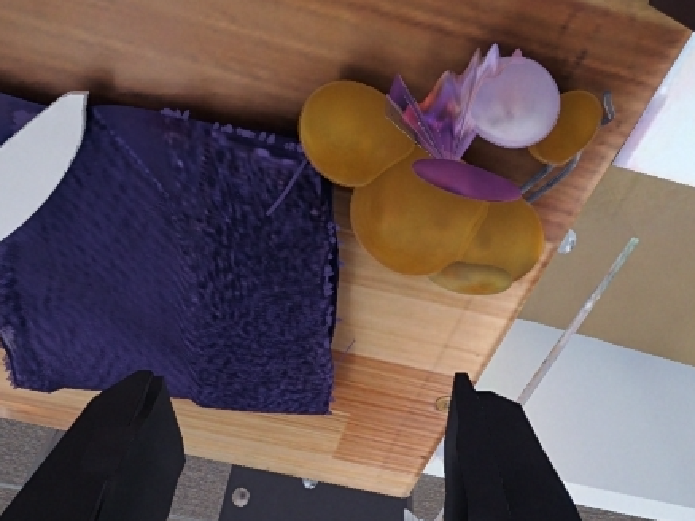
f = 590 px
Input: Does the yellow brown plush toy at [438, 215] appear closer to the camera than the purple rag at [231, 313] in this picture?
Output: yes
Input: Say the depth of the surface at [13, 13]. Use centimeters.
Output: approximately 12.9 centimetres
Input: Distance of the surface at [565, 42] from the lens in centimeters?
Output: approximately 12.4 centimetres
